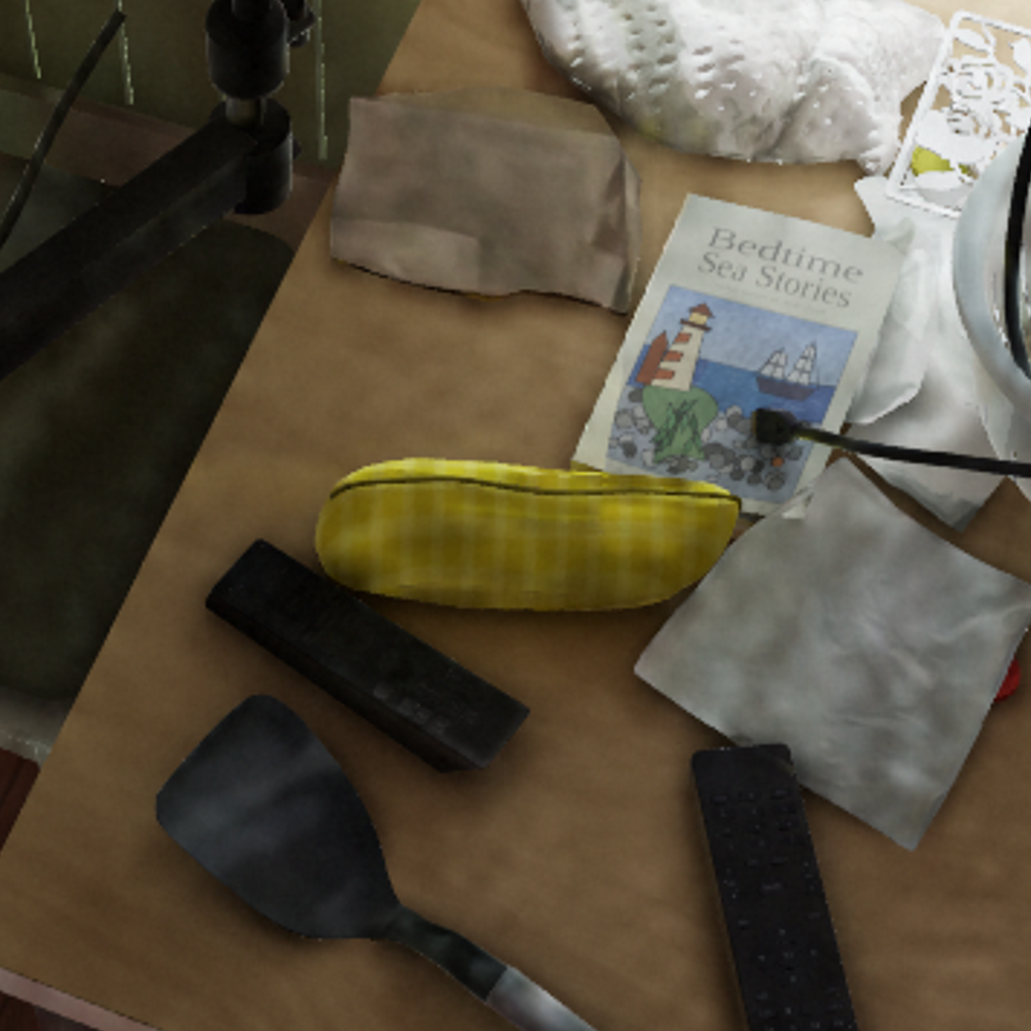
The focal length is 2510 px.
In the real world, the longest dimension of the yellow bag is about 0.21 meters.
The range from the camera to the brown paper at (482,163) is 1.49 meters.
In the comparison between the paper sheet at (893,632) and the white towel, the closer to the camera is the paper sheet.
